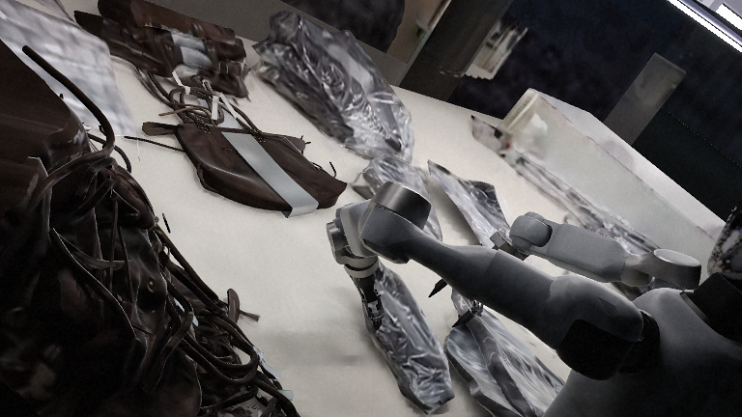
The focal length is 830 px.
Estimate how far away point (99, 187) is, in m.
1.192
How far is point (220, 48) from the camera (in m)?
2.697
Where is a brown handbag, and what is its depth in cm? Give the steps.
Position in the image: (251, 160)
Edges: (173, 124), (337, 200)
Span in the image = √((337 - 173)² + (200 - 124)²) = 181 px
Actual span ≈ 49.6 cm
Depth = focal length · actual span / span in the image = 830 · 49.6 / 181 = 227.4 cm
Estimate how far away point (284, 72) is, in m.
2.894
